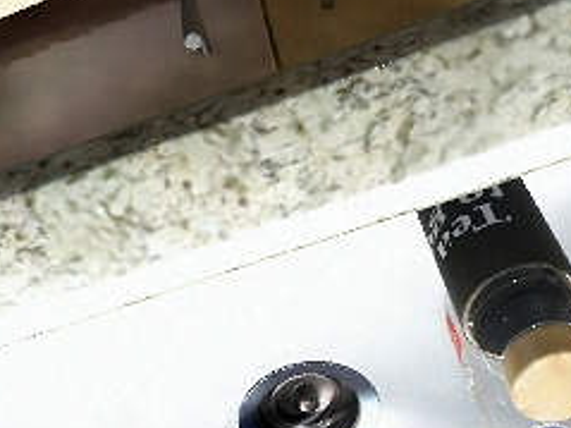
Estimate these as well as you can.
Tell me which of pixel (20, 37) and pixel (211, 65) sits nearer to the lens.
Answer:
Pixel (211, 65) is nearer the lens.
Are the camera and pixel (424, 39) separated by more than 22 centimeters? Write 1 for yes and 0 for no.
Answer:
1
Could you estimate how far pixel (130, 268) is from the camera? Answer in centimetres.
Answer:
Somewhere near 60.0 centimeters.
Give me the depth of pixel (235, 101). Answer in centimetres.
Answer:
About 57.0 centimeters from the camera.
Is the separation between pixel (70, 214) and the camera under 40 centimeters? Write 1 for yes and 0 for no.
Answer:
0
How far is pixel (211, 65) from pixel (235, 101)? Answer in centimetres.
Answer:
The distance is about 12.1 centimeters.
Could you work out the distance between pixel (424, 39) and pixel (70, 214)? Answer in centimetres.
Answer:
It's about 20.0 centimeters.
